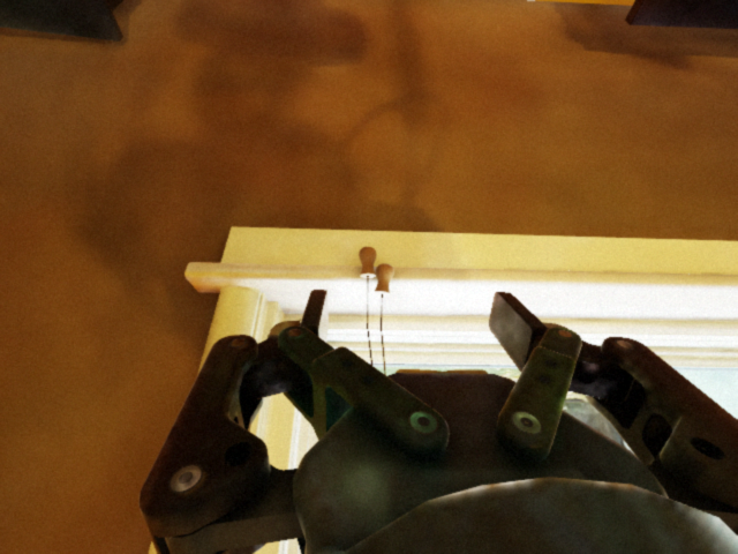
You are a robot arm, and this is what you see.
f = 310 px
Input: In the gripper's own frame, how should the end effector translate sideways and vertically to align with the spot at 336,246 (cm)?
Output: To line the gripper up with the spot at 336,246 in its own frame, it should move 5 cm left and 3 cm down.
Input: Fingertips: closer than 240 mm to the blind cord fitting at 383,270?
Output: yes
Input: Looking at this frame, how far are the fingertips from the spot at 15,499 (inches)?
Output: Measured at the fingertips, my distance to the spot at 15,499 is 14 in.
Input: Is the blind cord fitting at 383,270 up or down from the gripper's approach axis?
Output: To aim directly at the blind cord fitting at 383,270, the end effector must shift, in its own frame, down.
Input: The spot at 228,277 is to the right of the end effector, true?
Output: no
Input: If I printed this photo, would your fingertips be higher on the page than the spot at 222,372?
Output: Yes.
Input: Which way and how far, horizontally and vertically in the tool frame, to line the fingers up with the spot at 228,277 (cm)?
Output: To line the gripper up with the spot at 228,277 in its own frame, it should move 16 cm left and 5 cm down.
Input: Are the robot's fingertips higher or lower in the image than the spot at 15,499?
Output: The robot's fingertips are higher in the image.
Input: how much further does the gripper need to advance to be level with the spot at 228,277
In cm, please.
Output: Projected onto the approach axis, the distance from the fingertips to the spot at 228,277 comes to 15 cm.
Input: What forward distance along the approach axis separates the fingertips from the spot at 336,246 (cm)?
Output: Along the tool axis, the spot at 336,246 sits beyond the tool tip by 20 cm.
